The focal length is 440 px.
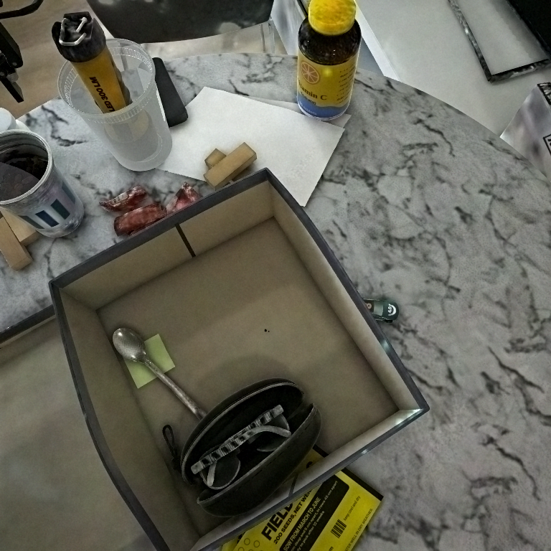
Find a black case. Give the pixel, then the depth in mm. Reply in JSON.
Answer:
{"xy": [270, 470], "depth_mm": 436}

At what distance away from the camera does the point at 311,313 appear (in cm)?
56.0

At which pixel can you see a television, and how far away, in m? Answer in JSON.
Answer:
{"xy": [539, 20], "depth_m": 0.801}

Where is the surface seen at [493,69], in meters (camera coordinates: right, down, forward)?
(0.424, -0.401, 0.854)

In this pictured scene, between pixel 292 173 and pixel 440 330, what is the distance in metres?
0.29

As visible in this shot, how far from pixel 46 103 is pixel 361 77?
0.49 meters

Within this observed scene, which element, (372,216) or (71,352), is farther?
(372,216)

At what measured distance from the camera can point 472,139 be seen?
25.35 inches

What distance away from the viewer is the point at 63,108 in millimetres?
679

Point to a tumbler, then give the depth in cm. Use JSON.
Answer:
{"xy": [60, 222], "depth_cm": 57.2}

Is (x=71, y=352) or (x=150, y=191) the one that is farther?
(x=150, y=191)

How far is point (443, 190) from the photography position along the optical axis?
61.8 centimetres

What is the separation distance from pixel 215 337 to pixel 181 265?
0.11m

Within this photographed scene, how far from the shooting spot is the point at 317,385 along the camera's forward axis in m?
0.53

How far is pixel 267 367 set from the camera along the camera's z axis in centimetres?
53.9

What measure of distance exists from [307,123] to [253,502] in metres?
0.51

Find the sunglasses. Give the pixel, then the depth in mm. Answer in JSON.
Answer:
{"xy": [222, 455], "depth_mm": 487}

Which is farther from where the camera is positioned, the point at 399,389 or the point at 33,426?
the point at 33,426

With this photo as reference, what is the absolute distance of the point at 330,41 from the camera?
53.4cm

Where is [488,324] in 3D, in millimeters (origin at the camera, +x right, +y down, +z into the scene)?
(269, 62, 554)

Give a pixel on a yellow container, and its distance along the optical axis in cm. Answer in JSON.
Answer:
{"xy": [316, 52], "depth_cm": 54.2}

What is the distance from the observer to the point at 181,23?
3.396 feet
